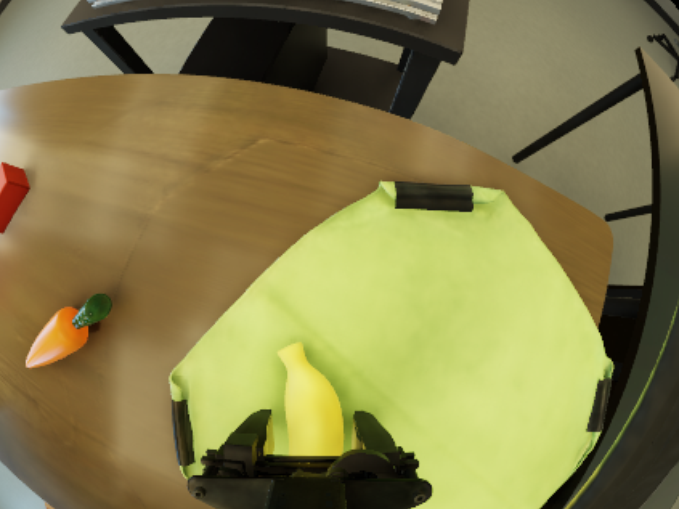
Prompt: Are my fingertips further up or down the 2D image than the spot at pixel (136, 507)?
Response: up

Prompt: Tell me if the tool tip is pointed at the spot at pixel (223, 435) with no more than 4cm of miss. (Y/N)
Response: N

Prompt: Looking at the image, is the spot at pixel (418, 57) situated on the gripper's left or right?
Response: right

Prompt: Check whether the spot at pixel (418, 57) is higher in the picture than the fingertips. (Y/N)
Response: Y

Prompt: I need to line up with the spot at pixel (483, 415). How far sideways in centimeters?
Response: 11.3cm to the right

